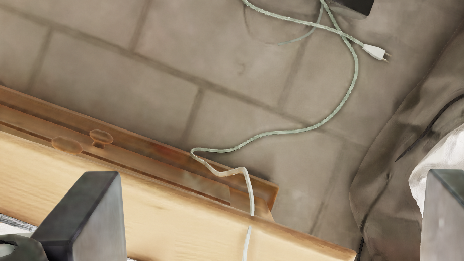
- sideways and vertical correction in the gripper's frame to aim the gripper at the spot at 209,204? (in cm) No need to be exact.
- 5 cm to the left, 15 cm down
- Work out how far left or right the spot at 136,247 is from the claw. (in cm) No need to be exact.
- 12 cm to the left
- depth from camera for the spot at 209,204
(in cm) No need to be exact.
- 56 cm
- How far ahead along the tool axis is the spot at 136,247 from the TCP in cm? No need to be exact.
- 39 cm
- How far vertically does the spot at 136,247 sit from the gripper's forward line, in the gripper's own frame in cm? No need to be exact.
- 19 cm down
